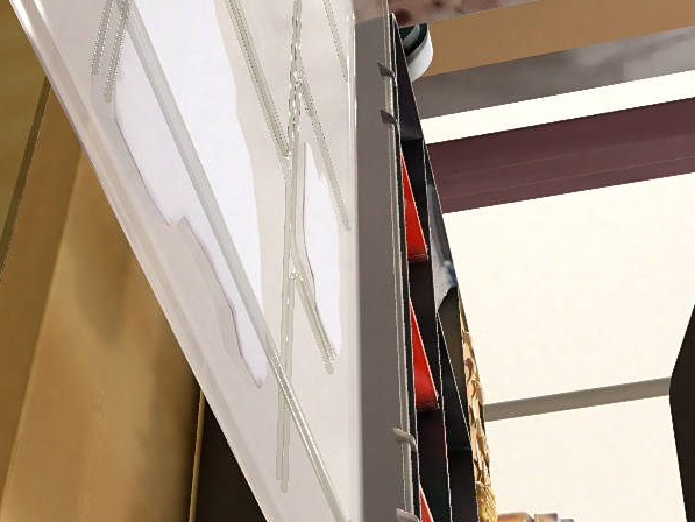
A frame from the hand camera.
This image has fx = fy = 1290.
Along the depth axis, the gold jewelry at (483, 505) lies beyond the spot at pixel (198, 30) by 22 centimeters.
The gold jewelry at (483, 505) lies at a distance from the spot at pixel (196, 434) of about 14 centimeters.
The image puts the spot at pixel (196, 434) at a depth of 29 centimeters.
